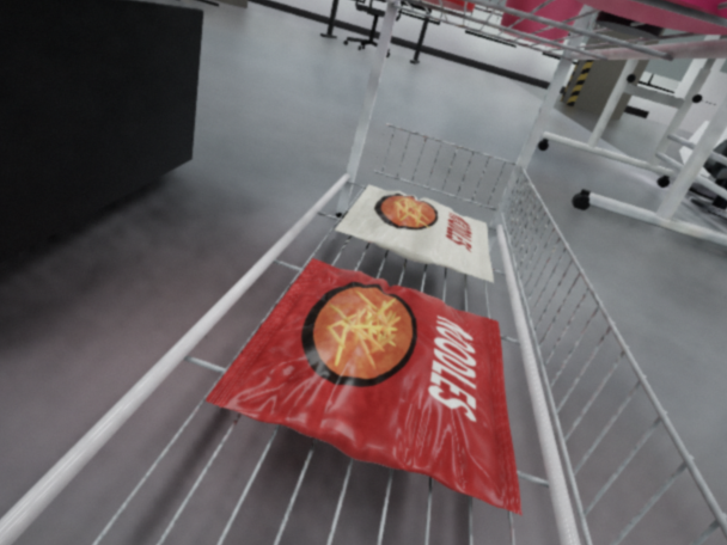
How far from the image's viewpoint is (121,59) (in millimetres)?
472

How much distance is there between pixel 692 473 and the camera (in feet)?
0.574

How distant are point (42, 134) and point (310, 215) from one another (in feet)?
0.872

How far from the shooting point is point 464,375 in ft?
1.036

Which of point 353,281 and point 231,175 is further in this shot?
point 231,175

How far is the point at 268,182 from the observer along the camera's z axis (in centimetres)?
83.6

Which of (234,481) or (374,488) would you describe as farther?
(374,488)

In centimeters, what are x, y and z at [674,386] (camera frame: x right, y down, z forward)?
(39.0, 14.3, 57.1)

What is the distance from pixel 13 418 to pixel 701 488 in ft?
1.281

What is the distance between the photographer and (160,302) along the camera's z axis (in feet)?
1.506

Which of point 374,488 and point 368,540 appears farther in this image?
point 374,488

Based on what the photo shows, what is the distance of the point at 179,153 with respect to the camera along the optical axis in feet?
2.194

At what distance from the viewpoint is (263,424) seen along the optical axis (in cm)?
36.0

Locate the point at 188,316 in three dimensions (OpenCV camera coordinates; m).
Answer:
(-0.172, 0.043, 0.452)

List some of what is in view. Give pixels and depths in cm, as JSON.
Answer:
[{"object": "white wire rack", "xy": [44, 487], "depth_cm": 20.0}, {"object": "white noodle packet", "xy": [392, 225], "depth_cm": 52.4}, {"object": "red noodle packet", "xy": [342, 389], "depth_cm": 26.9}]

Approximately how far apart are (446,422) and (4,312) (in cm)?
38.2

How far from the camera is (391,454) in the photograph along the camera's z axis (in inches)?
9.70

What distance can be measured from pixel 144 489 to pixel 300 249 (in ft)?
1.276
